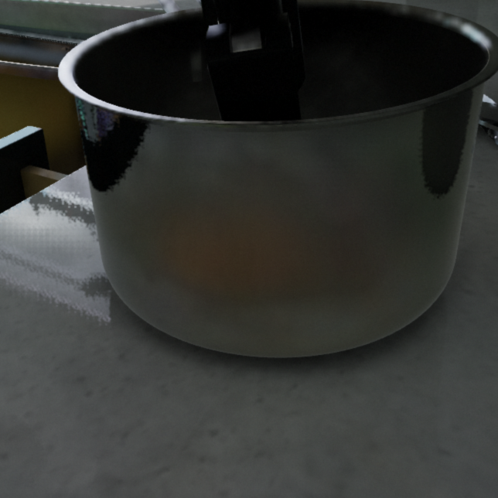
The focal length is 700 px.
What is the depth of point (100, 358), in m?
0.28
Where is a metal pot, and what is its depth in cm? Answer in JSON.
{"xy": [233, 208], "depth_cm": 23.1}
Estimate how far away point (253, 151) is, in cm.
21.9
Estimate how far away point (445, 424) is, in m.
0.24
